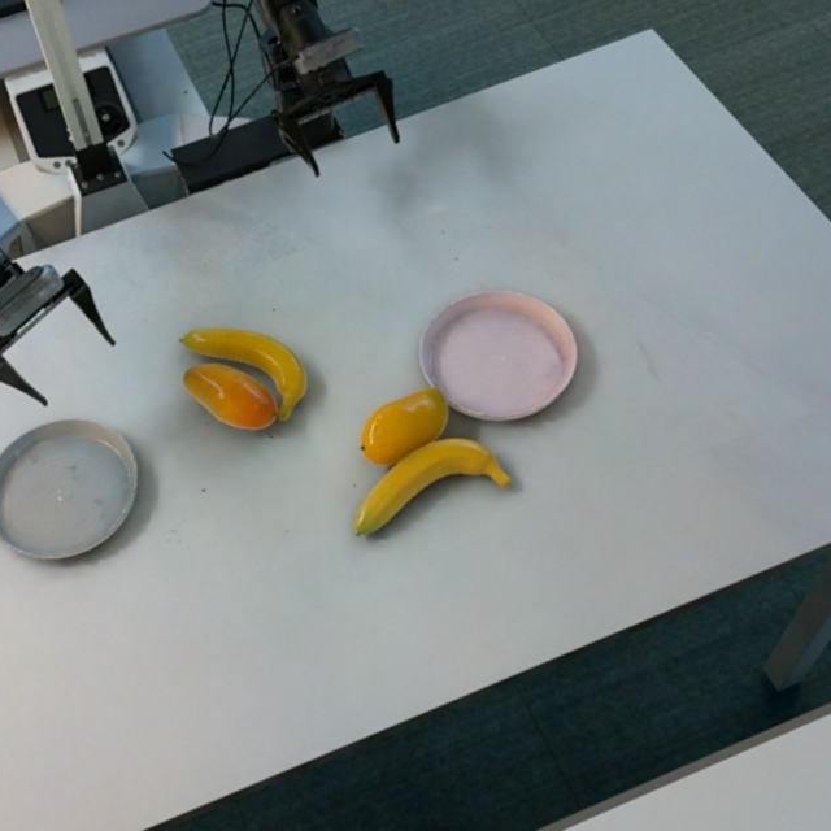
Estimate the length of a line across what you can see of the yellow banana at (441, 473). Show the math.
Physical size ≈ 15.4 cm
Edge pixels: (363, 500), (494, 456)
Apparent size = √((494 - 363)² + (500 - 456)²) = 138 px
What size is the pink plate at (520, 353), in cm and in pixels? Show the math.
Physical size ≈ 18.3 cm
Edge pixels: (419, 355), (576, 355)
Apparent size = 576 - 419 = 157 px
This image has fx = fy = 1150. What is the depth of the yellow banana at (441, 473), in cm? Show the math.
Distance from the camera = focal length · physical size / apparent size = 1150 · 15.4 / 138 = 128.3 cm
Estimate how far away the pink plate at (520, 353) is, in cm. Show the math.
Distance from the camera = focal length · physical size / apparent size = 1150 · 18.3 / 157 = 134.0 cm
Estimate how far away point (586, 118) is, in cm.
158.3
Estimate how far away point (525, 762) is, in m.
1.85
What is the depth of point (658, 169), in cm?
151.6
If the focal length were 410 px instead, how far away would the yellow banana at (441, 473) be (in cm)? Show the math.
Distance from the camera = focal length · physical size / apparent size = 410 · 15.4 / 138 = 45.8 cm
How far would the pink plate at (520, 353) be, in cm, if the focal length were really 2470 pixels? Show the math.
Distance from the camera = focal length · physical size / apparent size = 2470 · 18.3 / 157 = 287.9 cm
